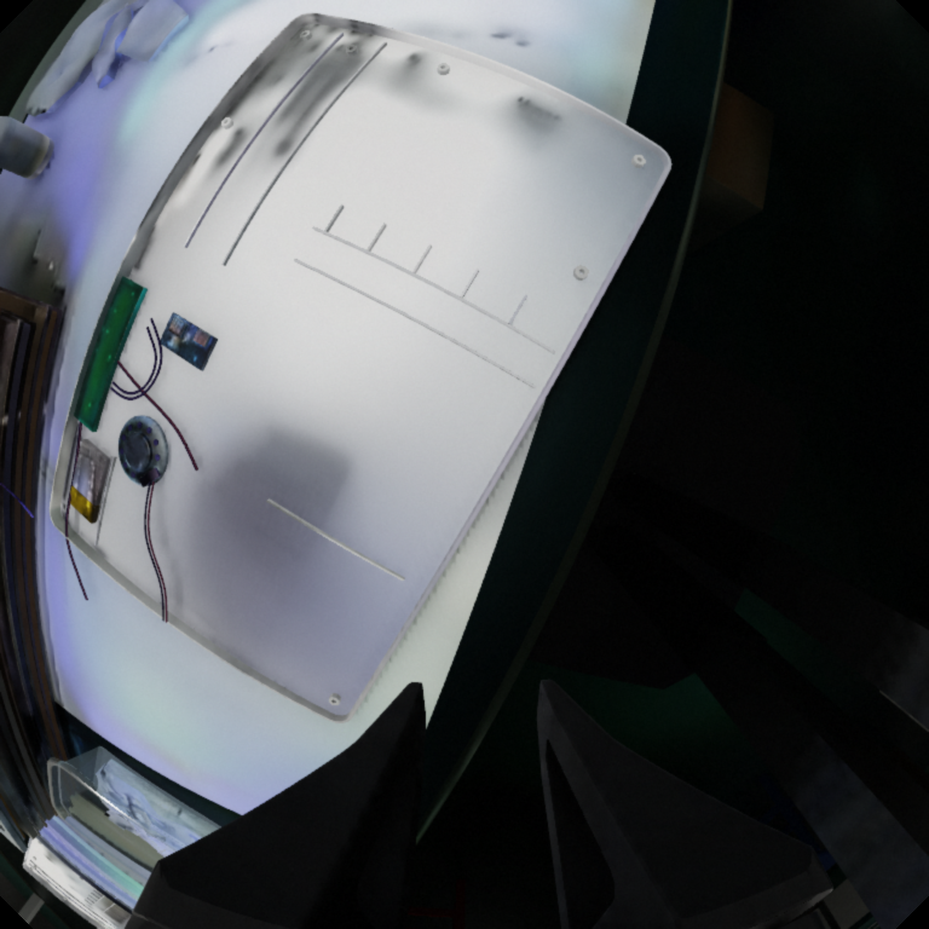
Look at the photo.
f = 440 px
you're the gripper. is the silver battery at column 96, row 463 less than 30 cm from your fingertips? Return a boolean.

True

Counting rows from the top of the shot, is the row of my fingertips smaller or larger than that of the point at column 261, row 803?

The row number is smaller for the fingertips.

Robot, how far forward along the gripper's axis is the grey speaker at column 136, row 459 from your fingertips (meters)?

0.062 m forward.

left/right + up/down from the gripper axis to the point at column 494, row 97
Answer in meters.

The alignment correction needed for the point at column 494, row 97 in the gripper's frame is 0.006 m right and 0.189 m up.

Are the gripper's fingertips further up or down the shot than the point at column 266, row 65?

The gripper's fingertips are further down in the shot.

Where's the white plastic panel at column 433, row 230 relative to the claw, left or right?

I'm going with left.

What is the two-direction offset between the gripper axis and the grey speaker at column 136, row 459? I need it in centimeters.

The gripper should go 14.3 cm left and 4.5 cm up.

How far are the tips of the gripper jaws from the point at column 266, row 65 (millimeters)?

Something like 260 mm.

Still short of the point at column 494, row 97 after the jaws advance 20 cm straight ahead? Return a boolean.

False

